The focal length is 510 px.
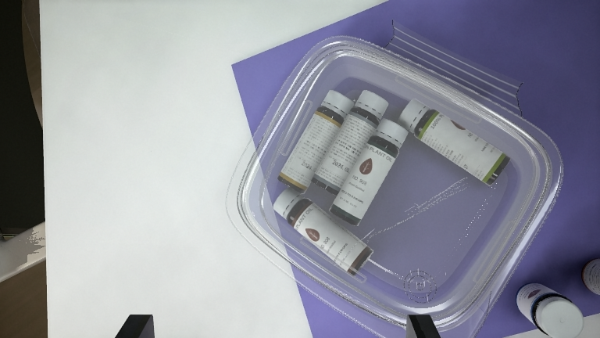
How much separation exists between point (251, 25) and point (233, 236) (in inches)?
6.84

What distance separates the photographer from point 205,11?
1.423ft

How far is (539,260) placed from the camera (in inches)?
13.66

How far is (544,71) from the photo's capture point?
14.15 inches

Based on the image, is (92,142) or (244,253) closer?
(244,253)

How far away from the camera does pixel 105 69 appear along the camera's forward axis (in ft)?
1.483

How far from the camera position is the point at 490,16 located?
0.373m

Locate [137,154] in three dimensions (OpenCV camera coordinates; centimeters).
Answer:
(-13.9, -1.2, 43.5)

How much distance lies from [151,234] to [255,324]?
0.115 meters

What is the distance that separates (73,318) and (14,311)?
105.9 centimetres

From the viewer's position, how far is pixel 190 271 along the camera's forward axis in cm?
41.1

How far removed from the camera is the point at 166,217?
0.421 metres

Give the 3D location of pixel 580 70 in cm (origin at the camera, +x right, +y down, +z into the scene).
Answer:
(19.5, -6.8, 35.4)

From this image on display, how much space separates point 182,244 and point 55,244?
12.2cm

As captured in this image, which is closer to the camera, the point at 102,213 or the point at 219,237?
the point at 219,237

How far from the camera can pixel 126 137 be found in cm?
43.9

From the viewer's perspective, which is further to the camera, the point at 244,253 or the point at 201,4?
the point at 201,4
